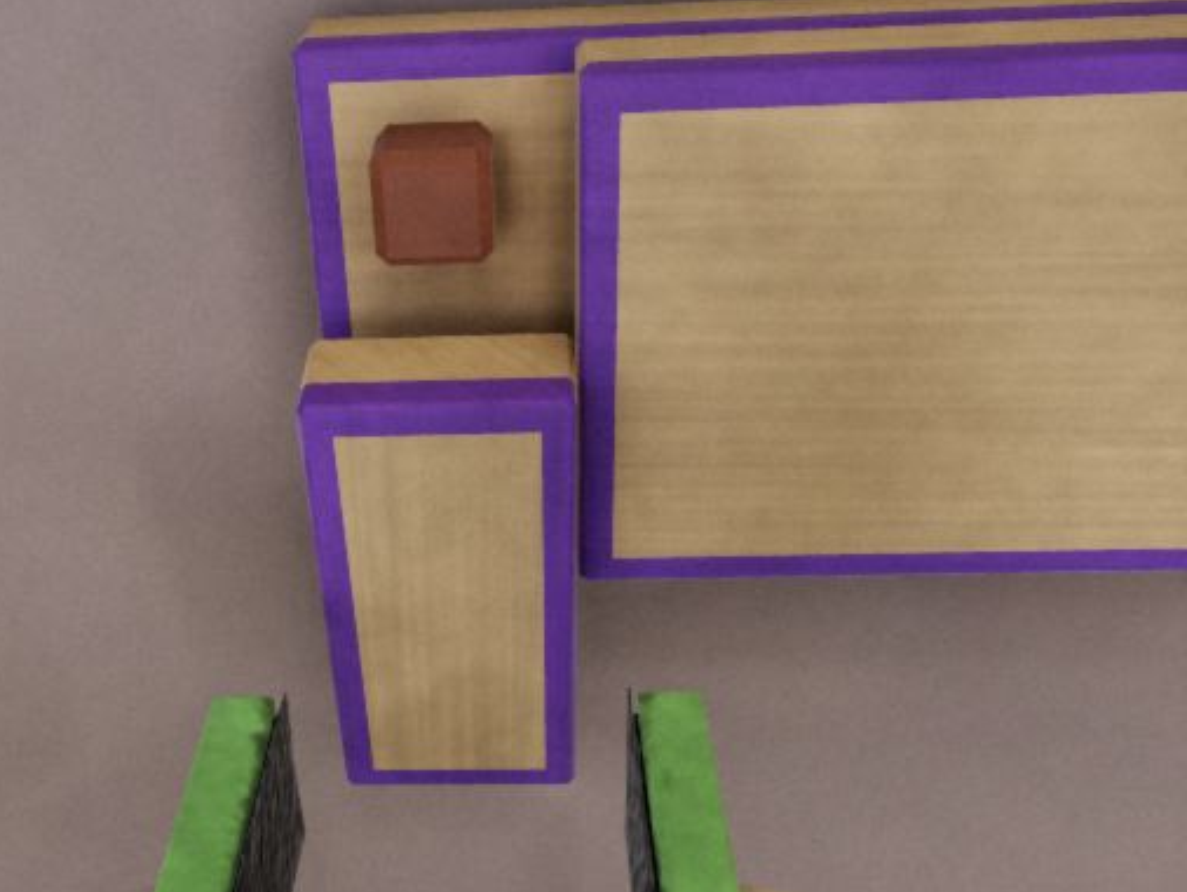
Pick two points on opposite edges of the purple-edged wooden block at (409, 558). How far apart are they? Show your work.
Physical size ≈ 3.1 cm
Edge pixels: (317, 558), (576, 558)
Size in pixels = 576 − 317 = 259 px
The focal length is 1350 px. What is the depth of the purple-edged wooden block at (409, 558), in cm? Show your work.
Depth = focal length × physical size / size in pixels = 1350 × 3.1 / 259 = 16.2 cm
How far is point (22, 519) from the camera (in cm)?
20.8
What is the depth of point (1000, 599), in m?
0.21
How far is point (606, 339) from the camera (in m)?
0.15
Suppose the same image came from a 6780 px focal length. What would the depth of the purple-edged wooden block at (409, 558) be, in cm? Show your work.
Depth = focal length × physical size / size in pixels = 6780 × 3.1 / 259 = 81.2 cm
